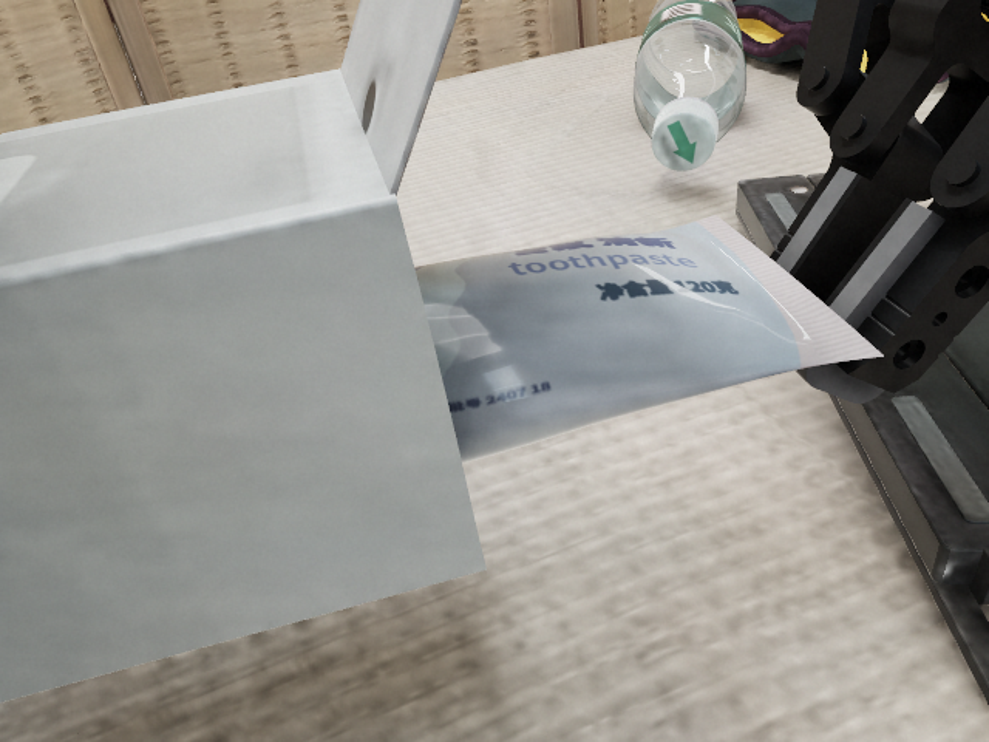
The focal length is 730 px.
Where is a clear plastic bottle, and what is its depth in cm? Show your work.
Position in the image: (711, 39)
Opposite edges: (635, 71), (746, 71)
Size in pixels = 746 − 635 = 111 px
True size ≈ 5.8 cm
Distance from the camera = focal length × true size ÷ size in pixels = 730 × 5.8 ÷ 111 = 38.1 cm
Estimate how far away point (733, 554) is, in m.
0.19
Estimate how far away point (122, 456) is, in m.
0.10
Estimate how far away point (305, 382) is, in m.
0.10
